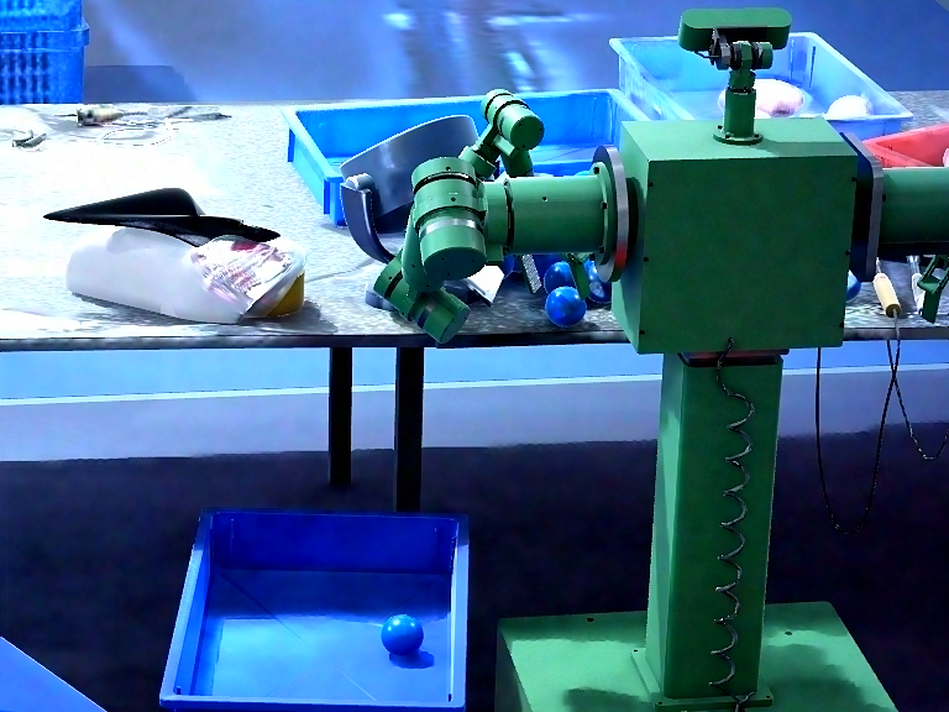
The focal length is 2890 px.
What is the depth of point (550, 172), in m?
4.954
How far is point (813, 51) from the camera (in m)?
5.672
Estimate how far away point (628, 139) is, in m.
4.033
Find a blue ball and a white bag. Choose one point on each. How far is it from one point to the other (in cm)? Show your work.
Blue ball: pixel (400, 632), depth ≈ 427.9 cm
White bag: pixel (214, 281), depth ≈ 442.9 cm
Offset in the image plane ≈ 59.9 cm
Depth offset = 442.9 − 427.9 = 15.0 cm
Distance = √(offset in the image plane² + depth offset²) = √(59.9² + 15.0²) = 61.7 cm
